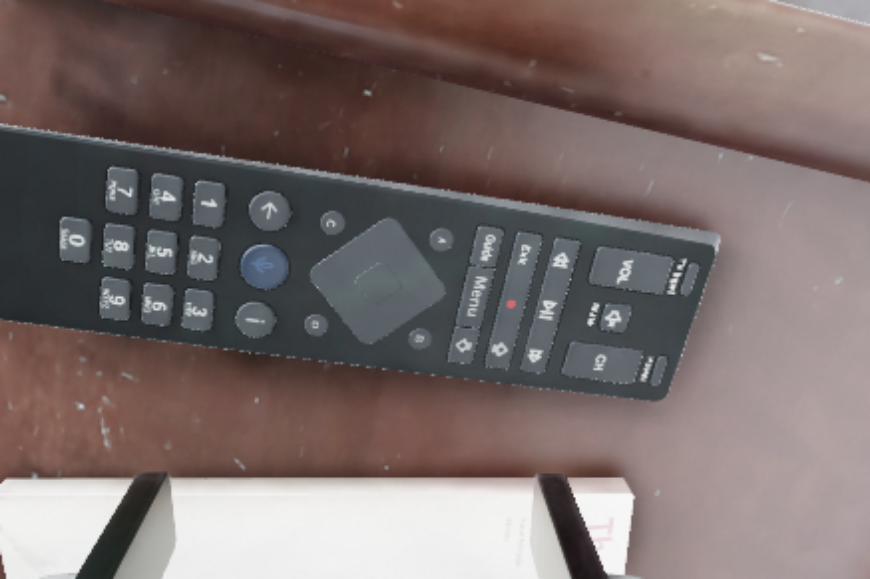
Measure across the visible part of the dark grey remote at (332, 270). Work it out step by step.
True span ≈ 4.7 cm
Edges: (319, 361), (346, 175)
Apparent span = √((346 - 319)² + (361 - 175)²) = 188 px
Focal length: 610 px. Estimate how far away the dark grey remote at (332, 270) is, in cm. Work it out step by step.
Distance from the camera = focal length · true span / apparent span = 610 · 4.7 / 188 = 15.2 cm
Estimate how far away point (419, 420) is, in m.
0.179
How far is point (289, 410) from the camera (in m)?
0.178
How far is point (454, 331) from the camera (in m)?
0.148
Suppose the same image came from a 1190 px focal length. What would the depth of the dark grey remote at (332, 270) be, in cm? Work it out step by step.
Distance from the camera = focal length · true span / apparent span = 1190 · 4.7 / 188 = 29.8 cm
